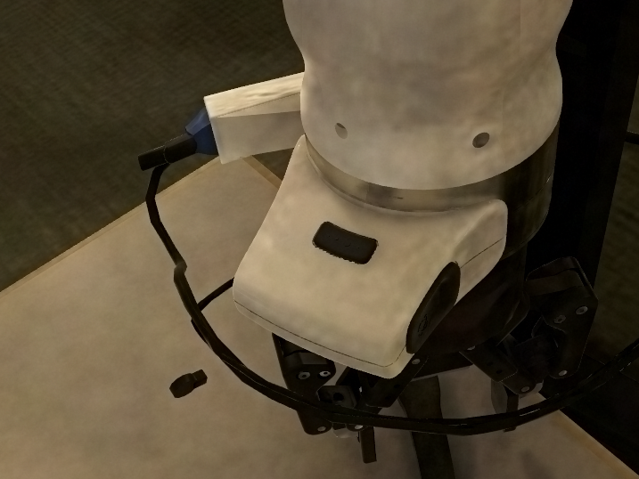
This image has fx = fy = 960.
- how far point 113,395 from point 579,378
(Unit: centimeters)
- 55.4 centimeters.
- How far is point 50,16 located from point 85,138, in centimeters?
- 33.9 centimeters.
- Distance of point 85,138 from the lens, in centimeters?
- 140.8 centimeters.
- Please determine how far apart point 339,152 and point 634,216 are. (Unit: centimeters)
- 95.6 centimeters.
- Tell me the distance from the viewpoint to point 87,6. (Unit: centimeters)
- 163.7 centimeters.
